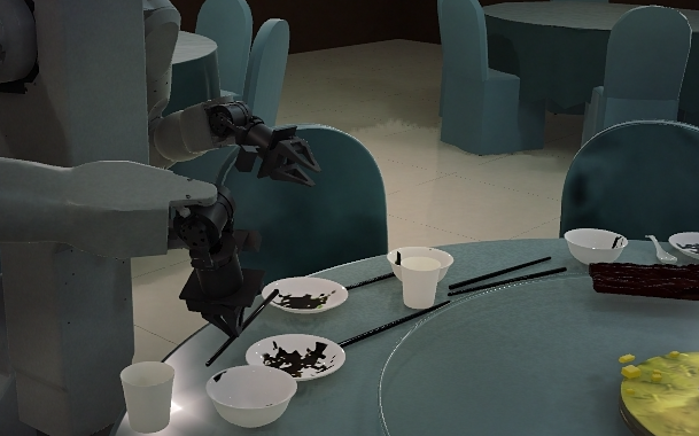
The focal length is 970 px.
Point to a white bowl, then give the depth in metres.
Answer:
(246,399), 1.292 metres

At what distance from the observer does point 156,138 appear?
206.8 cm

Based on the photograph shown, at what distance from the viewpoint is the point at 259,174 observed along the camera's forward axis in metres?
1.793

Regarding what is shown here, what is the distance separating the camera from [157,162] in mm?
2163

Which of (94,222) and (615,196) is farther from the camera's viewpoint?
(615,196)

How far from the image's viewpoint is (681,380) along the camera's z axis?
4.399 ft

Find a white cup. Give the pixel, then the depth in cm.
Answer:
(142, 404), 120.1 cm

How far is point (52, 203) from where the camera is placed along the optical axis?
1160 millimetres

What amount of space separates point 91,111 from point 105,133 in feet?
0.165

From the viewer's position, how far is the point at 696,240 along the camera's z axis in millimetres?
1956

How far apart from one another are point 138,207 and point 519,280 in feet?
2.668

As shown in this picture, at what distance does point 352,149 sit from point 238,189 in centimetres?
29.6

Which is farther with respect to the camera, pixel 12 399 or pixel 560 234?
pixel 560 234

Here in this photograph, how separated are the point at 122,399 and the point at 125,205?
858 millimetres

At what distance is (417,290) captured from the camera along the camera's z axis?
1.601 m

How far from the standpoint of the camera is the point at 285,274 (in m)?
2.130

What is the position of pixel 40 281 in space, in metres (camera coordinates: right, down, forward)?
(-0.550, 0.114, 1.732)

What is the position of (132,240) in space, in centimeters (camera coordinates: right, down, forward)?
(-26.7, 2.8, 119.6)

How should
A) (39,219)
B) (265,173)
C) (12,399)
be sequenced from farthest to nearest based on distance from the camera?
1. (12,399)
2. (265,173)
3. (39,219)
